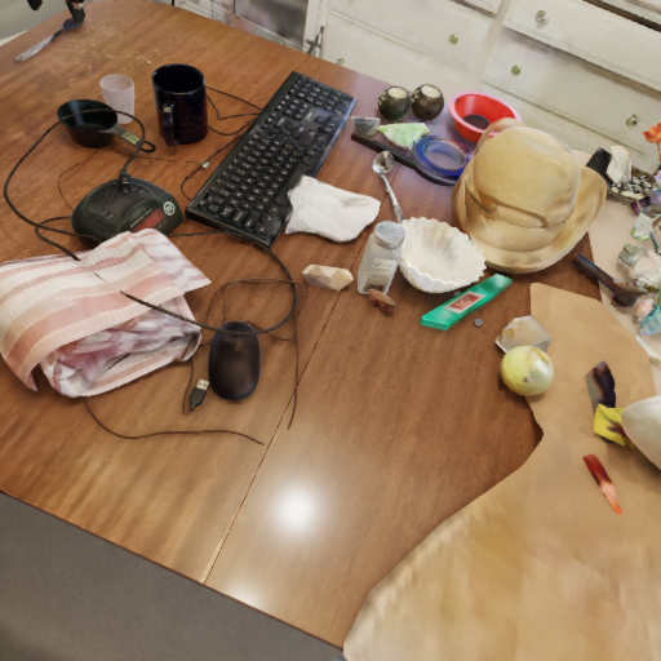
In camera coordinates, the tan hat at 528,207 has a depth of 791 millimeters.
The estimated depth of the black mug at 176,89 from the camera is 870 millimeters.
The yellow-green ball at 520,368 lies at a distance from the black mug at 176,89 of about 704 millimeters.
